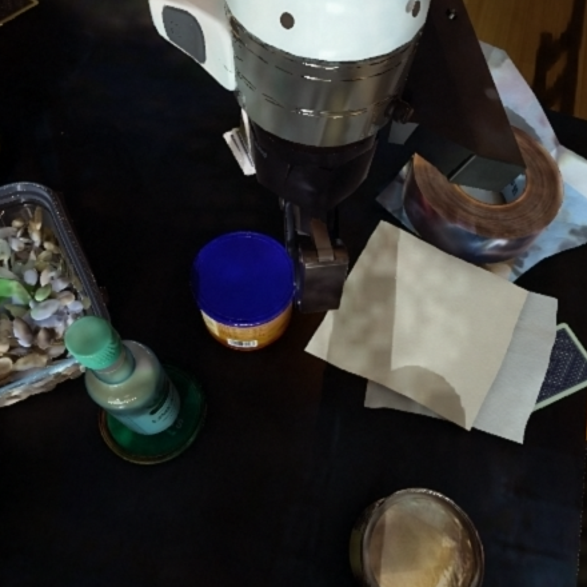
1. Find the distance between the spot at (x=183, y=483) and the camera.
Roughly 39.7 cm
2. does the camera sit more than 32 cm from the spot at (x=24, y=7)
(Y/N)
Y
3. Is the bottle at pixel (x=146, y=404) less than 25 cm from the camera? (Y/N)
N
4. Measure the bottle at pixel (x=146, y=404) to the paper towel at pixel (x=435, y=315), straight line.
Roughly 27.7 cm
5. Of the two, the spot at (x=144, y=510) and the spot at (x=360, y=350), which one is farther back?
The spot at (x=360, y=350)
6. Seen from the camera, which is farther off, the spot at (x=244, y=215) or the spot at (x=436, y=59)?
The spot at (x=244, y=215)
